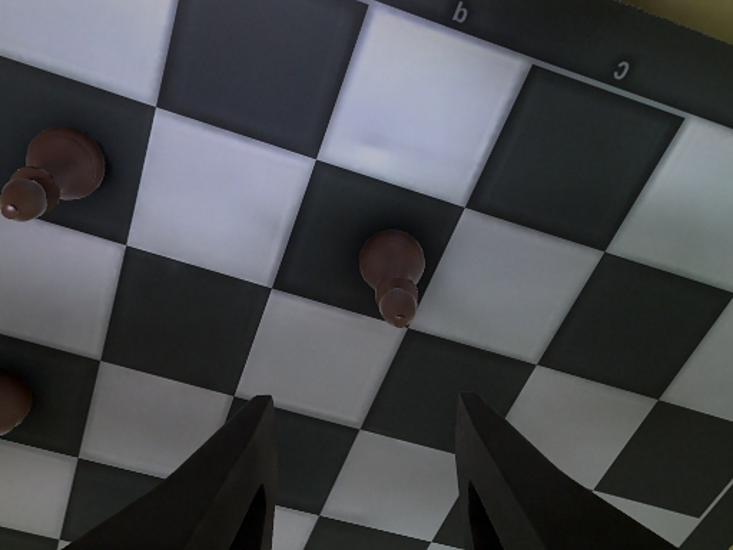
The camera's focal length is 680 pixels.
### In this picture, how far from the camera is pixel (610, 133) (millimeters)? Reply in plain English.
Roughly 150mm from the viewpoint.

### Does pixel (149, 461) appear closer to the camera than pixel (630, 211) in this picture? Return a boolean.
False

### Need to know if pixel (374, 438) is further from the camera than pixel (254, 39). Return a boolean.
True

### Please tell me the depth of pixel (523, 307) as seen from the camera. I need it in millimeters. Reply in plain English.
It's roughly 171mm from the lens.

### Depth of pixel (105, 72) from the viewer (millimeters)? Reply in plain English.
Roughly 144mm from the viewpoint.

